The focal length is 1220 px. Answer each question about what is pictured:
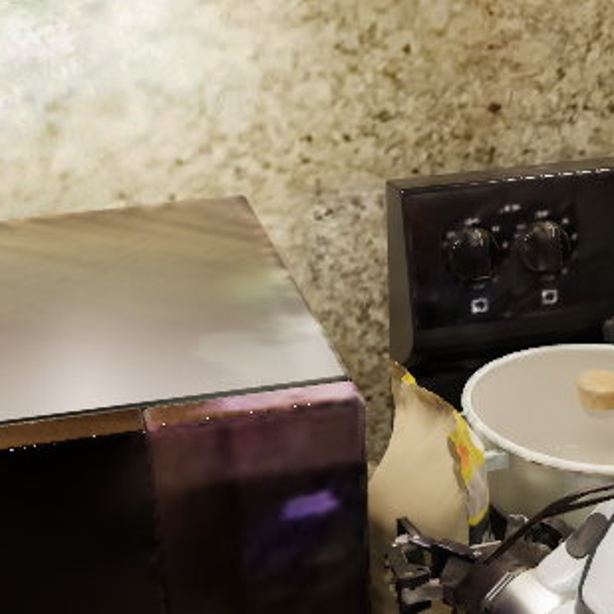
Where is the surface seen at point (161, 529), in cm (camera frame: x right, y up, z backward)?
(-9.2, -14.1, -77.7)

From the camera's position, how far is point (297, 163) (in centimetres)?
124.7

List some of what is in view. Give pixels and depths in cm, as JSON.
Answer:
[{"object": "cookware", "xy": [603, 400], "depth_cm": 108.0}]

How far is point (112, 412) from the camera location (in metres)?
0.774

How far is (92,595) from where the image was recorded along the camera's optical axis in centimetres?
78.4

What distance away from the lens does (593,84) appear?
1.281 m

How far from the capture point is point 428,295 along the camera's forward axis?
3.935ft

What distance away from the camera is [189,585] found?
0.796 meters

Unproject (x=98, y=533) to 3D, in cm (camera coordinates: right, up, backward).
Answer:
(-13.1, -14.2, -76.8)

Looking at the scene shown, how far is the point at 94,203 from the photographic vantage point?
1219mm

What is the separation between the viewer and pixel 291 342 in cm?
86.0

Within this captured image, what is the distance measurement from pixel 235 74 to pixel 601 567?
0.703m
